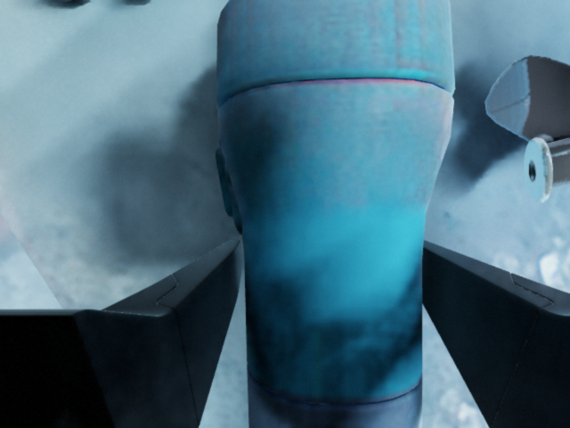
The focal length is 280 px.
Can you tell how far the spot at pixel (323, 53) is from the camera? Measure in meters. 0.062m
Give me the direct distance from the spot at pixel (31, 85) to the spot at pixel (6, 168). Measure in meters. 0.047m
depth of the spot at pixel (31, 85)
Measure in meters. 0.151m
